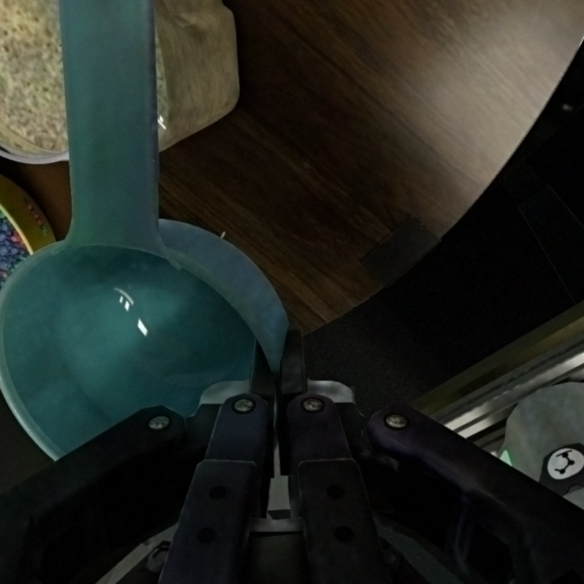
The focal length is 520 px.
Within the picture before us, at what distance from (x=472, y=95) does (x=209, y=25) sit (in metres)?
0.159

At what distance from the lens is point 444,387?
720 mm

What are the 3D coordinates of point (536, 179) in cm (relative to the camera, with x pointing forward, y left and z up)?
(124.1, -57.4, 26.3)

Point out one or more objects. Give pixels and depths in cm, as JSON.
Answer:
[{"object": "yellow bowl", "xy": [10, 196], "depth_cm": 36.4}]

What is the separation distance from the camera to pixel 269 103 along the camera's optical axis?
344mm

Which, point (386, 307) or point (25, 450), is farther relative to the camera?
point (386, 307)

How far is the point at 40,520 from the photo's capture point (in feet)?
0.297

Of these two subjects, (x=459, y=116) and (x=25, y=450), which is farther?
(x=25, y=450)

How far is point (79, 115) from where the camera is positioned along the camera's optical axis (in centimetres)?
12.3

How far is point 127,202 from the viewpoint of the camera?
0.126m

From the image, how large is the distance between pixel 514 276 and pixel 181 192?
1.307 meters

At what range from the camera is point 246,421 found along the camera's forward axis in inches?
4.49

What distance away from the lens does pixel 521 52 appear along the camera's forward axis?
0.305 m

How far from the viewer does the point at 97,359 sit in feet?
0.633

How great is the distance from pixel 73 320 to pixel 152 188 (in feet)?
0.269

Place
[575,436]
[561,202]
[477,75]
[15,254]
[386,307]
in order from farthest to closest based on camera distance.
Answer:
[386,307] > [561,202] > [575,436] > [15,254] > [477,75]

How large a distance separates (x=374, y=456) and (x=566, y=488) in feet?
1.627

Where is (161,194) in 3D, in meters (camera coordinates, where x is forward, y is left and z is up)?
(0.388, 0.097, 0.072)
